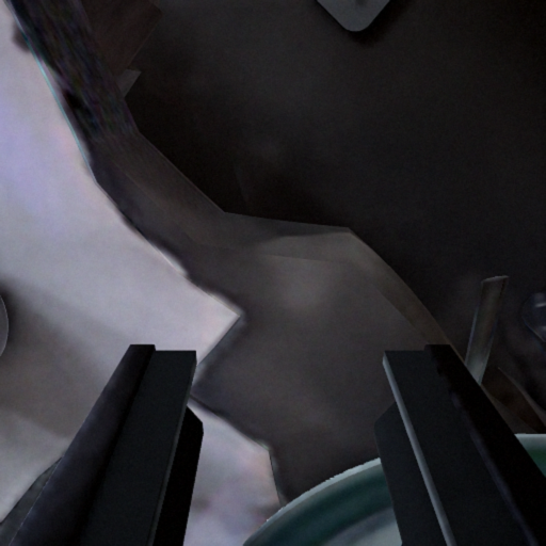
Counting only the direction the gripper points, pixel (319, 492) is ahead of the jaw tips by 0.04m.
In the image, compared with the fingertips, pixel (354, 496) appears lower.
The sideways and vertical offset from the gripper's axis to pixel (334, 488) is 0.02m right and 0.08m down.
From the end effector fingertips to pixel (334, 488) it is 0.10m.
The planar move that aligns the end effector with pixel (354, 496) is 0.03m right and 0.09m down.
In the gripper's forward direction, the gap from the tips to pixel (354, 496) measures 0.05m.
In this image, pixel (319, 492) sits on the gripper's right.
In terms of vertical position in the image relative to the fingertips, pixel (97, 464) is further down.
